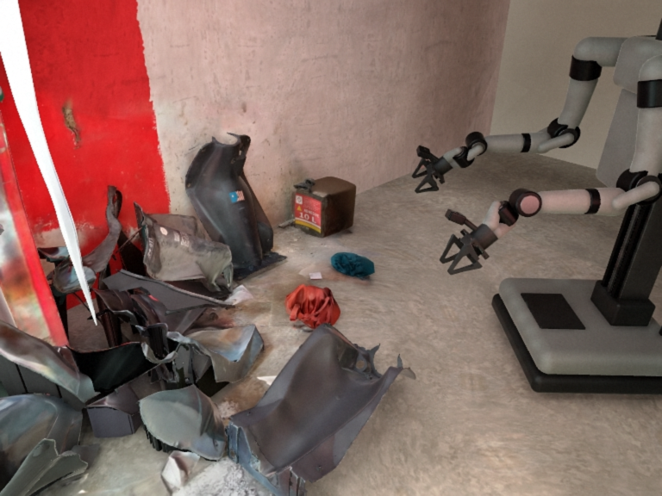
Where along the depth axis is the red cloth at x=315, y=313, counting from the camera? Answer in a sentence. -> That's 1.9 meters.
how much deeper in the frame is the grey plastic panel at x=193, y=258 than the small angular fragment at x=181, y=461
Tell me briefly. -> 0.6 meters farther.
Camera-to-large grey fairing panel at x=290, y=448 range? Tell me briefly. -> Roughly 1.4 meters from the viewpoint.
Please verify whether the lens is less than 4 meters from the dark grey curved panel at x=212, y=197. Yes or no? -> yes
